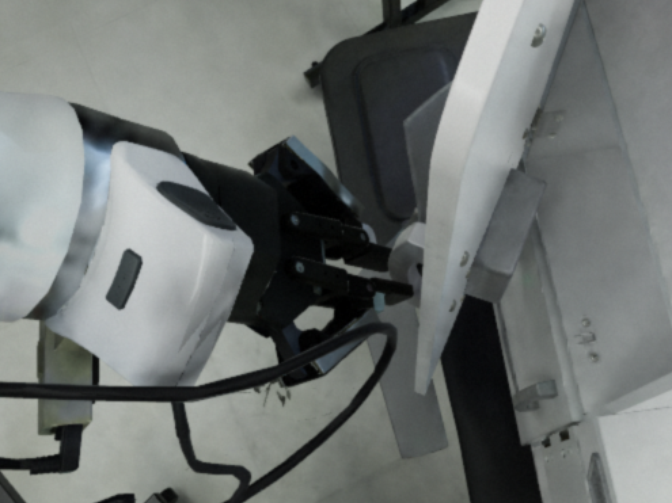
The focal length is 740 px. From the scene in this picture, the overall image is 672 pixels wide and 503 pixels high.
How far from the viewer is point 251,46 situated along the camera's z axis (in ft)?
5.618

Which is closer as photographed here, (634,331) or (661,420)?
(661,420)

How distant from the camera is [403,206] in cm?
124.3

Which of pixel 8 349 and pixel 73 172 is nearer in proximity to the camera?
pixel 73 172

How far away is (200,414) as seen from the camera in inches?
57.73

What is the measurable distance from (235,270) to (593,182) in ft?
1.711

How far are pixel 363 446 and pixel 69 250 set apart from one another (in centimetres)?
122.6

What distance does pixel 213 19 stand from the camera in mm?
1746

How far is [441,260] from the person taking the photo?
0.279m

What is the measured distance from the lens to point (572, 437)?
63.4cm

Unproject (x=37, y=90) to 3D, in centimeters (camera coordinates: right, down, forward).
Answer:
(-70.6, -38.2, 173.4)

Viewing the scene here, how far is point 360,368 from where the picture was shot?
146.3cm

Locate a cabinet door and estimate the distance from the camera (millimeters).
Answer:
(500, 227), 542 millimeters

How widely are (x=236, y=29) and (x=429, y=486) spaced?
1104 millimetres

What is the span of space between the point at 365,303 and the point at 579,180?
1.200 ft

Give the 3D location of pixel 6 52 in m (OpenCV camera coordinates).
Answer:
(-0.800, -0.484, 1.776)

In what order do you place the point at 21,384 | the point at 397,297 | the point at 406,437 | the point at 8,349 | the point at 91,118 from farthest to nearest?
the point at 8,349 → the point at 406,437 → the point at 397,297 → the point at 91,118 → the point at 21,384

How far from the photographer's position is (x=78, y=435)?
1.145 feet
